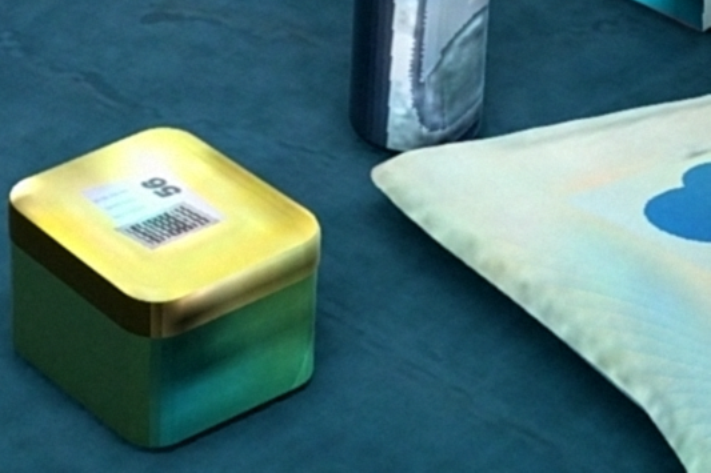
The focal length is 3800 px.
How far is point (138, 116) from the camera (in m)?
1.317
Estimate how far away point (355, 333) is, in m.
1.210
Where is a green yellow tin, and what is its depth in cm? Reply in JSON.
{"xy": [172, 376], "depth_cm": 114.3}
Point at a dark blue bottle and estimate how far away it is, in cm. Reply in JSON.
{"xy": [442, 52], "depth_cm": 126.8}
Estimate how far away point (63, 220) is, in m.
1.164
